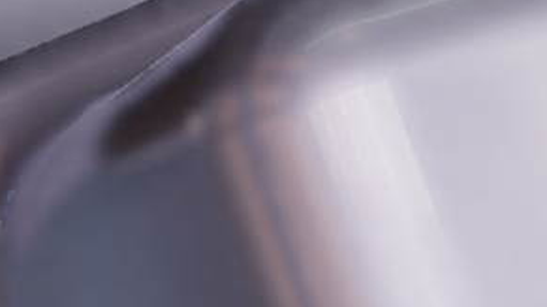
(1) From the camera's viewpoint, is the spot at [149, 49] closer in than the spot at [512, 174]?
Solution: nope
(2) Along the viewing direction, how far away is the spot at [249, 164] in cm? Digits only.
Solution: 66.6
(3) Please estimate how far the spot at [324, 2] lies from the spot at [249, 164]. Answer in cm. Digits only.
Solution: 3.3
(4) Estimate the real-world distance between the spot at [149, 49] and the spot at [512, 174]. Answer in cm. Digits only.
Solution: 15.3
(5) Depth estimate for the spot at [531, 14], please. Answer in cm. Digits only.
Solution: 67.4
